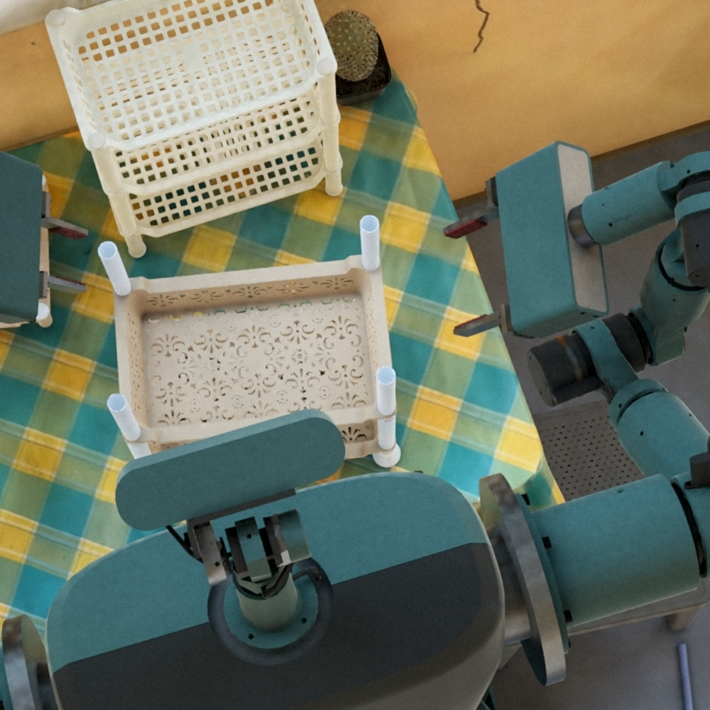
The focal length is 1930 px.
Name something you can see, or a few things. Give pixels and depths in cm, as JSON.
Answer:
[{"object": "beige basket rack", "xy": [142, 389], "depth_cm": 197.0}, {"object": "white tube", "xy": [127, 424], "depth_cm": 185.7}]

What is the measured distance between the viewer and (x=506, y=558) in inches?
57.32

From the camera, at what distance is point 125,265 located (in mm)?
2164

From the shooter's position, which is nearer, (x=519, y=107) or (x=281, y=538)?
(x=281, y=538)

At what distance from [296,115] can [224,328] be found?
0.788 ft

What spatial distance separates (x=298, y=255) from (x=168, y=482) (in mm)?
920

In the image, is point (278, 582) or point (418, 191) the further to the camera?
point (418, 191)

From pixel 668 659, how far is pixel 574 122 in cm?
75.9

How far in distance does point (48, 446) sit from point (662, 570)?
2.822 ft

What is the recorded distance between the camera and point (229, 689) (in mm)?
1366

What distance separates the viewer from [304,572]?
1.39 meters

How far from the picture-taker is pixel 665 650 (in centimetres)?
267.4

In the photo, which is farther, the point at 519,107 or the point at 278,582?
the point at 519,107

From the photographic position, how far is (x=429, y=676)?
54.09 inches

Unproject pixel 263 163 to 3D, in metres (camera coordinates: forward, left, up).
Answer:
(2.159, 0.103, 0.213)

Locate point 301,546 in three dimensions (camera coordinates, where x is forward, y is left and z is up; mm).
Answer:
(1286, 35, -127)

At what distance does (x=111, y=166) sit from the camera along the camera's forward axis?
1.91m

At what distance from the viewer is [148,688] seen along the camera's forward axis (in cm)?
137.0
